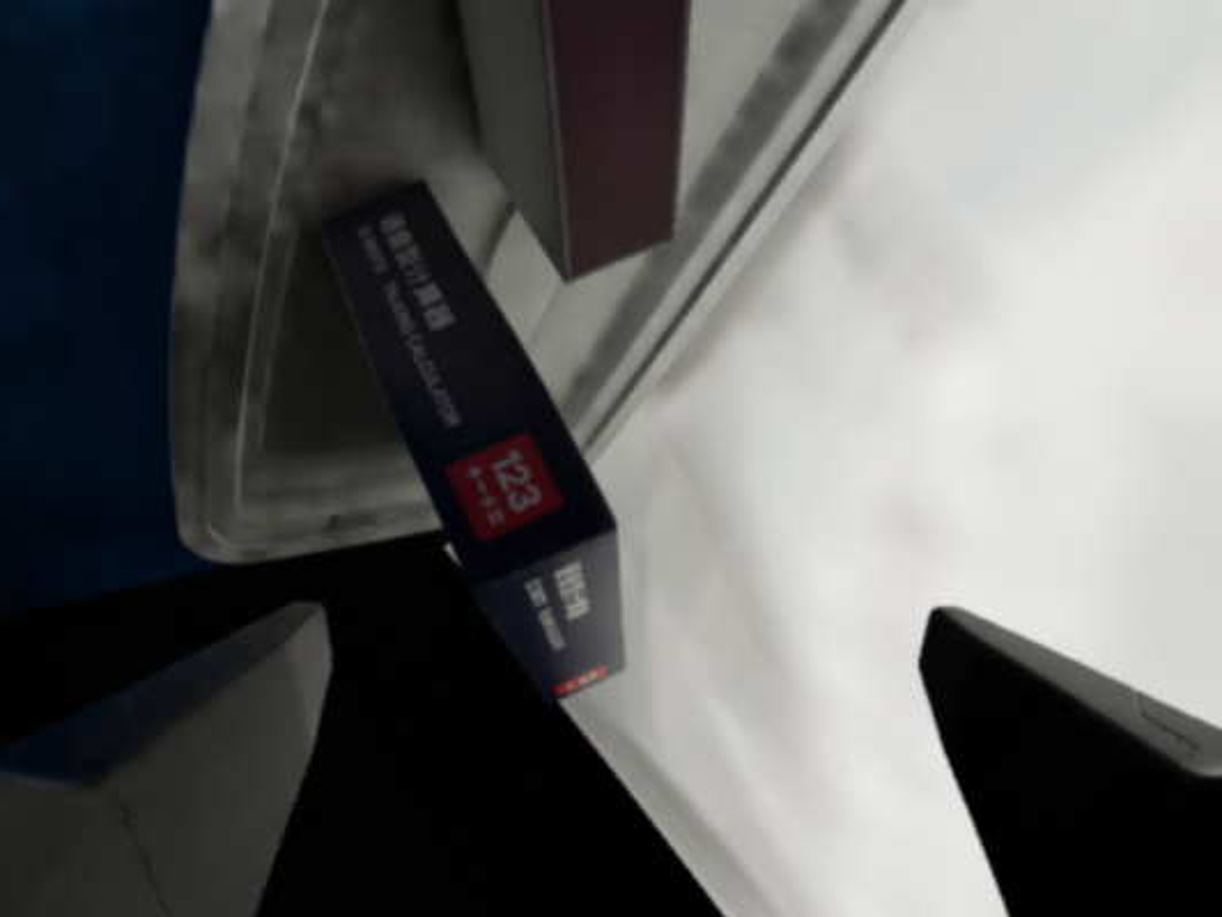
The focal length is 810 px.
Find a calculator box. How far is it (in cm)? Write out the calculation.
Pixel: (529, 458)
Edges: (418, 470), (557, 408)
Span in pixels = sqrt((557 - 418)**2 + (470 - 408)**2) = 152 px
Real span ~ 3.9 cm
Distance from the camera = focal length * real span / span in pixels = 810 * 3.9 / 152 = 20.8 cm
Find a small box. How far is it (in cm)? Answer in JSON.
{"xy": [563, 49], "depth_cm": 14.8}
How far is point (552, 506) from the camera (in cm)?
19.6
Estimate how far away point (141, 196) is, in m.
0.201
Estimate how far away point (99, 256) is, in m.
0.212
